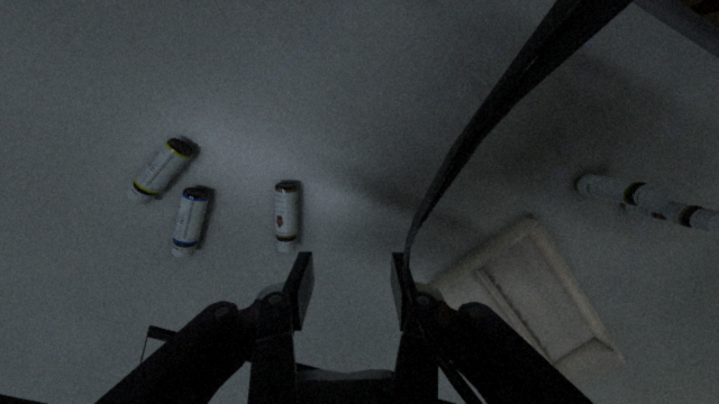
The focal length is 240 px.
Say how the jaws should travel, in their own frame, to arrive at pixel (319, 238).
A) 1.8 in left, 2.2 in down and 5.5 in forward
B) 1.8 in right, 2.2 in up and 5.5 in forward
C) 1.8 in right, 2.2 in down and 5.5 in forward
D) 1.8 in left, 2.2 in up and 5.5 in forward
A
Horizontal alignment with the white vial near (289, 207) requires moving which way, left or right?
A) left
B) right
A
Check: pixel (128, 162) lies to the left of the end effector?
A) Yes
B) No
A
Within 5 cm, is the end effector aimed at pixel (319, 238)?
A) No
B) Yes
A
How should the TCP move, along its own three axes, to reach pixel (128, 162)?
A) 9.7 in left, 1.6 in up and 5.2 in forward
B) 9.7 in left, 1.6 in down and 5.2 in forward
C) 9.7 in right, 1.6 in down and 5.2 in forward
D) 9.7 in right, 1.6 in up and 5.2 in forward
A
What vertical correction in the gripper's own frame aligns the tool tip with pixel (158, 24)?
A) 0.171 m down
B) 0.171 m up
B
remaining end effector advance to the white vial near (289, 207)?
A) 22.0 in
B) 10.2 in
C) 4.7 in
C
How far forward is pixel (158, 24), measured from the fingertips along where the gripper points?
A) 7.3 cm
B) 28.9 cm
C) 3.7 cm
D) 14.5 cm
D
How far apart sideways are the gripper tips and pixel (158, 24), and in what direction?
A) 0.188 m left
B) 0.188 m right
A
